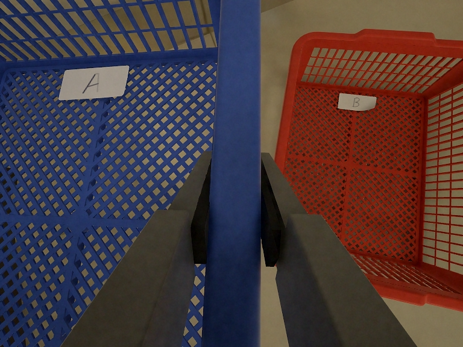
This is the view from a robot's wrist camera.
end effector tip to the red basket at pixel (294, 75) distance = 24.4 cm
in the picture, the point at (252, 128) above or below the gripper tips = above
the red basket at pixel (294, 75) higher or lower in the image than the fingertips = higher
